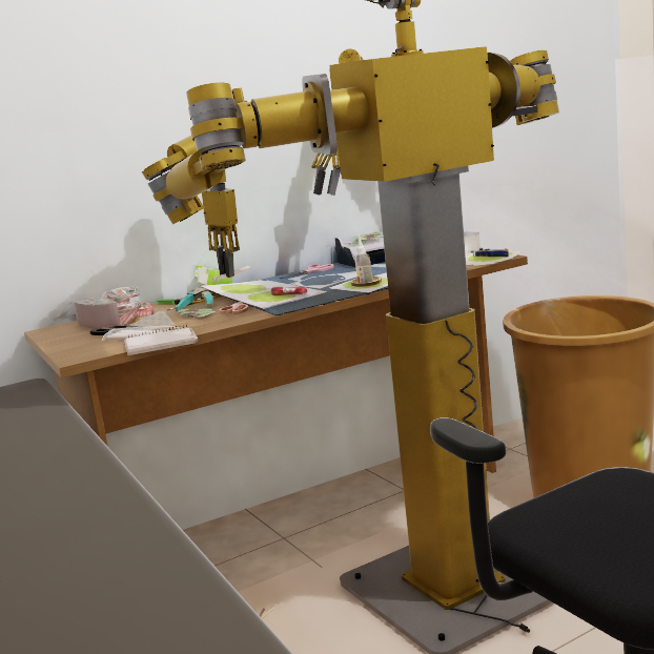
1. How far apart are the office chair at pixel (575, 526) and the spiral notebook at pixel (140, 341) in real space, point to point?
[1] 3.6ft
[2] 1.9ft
[1] 3.6ft
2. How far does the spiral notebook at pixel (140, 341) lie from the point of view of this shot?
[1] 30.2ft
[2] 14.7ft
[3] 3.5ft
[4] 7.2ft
[4] 7.2ft
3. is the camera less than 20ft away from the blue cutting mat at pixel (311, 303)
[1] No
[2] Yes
[2] Yes
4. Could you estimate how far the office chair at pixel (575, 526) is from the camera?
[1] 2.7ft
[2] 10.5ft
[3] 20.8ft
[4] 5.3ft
[4] 5.3ft
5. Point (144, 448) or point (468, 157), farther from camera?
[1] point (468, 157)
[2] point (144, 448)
[2] point (144, 448)
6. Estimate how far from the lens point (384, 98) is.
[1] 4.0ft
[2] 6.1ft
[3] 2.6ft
[2] 6.1ft
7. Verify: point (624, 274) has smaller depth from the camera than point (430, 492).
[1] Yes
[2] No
[2] No
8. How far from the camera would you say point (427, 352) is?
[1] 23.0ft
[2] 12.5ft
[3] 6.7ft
[3] 6.7ft
